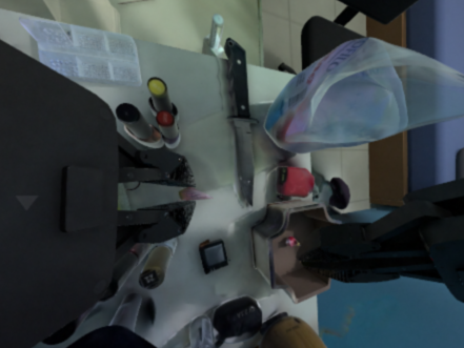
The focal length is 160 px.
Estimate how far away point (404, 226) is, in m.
0.127
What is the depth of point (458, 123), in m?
1.200
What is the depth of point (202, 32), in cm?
31.9
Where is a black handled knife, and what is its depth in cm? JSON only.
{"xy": [235, 55], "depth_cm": 22.6}
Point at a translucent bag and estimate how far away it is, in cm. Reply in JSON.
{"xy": [319, 115], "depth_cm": 11.2}
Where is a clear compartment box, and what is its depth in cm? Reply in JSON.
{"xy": [89, 62], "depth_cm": 17.2}
